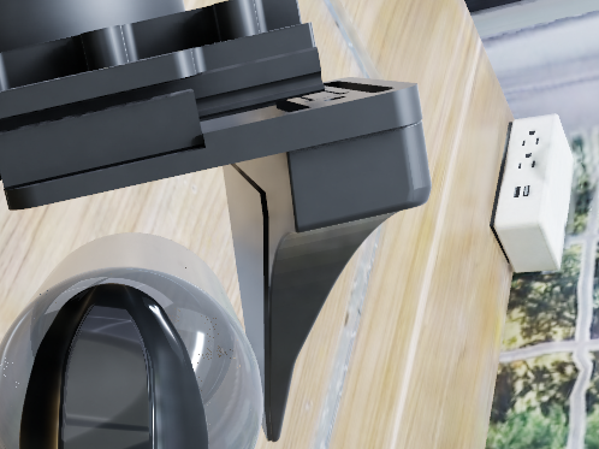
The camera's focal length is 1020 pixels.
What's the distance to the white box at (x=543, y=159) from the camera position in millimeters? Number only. 961
